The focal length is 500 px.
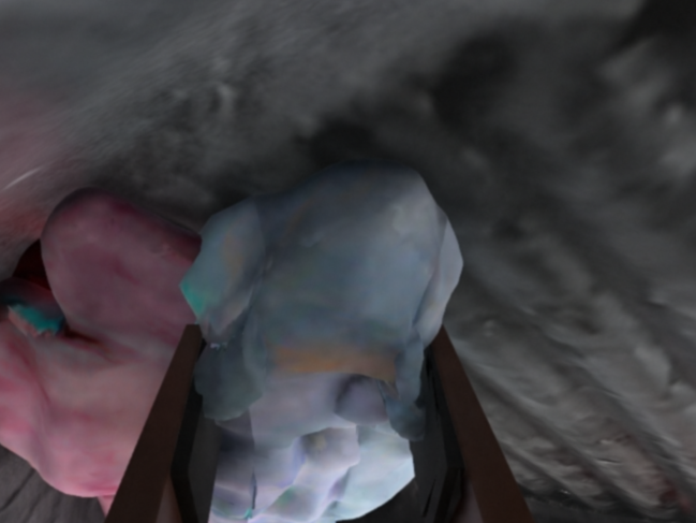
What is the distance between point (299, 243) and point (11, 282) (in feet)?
0.355

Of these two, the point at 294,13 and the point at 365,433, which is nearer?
the point at 294,13

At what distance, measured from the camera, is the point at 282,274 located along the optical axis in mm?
90

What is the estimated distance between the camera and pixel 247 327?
0.095 m

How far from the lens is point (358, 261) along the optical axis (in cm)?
8.4

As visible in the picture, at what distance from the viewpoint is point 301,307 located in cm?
9.3

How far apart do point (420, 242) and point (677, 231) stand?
0.041m

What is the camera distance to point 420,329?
0.098m

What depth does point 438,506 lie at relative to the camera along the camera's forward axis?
0.092 m

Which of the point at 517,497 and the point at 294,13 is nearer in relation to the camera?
the point at 294,13

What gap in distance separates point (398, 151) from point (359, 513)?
0.129 meters

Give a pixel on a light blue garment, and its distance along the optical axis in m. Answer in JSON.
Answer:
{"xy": [315, 336], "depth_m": 0.096}

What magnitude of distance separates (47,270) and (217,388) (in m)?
0.054

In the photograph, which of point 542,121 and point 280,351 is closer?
point 542,121

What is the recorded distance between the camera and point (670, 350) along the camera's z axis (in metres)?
0.123

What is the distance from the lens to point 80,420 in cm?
13.5

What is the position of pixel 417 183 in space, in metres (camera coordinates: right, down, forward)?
(0.011, -0.013, 0.082)

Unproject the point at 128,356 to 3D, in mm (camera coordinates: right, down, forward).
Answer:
(-61, 26, 133)
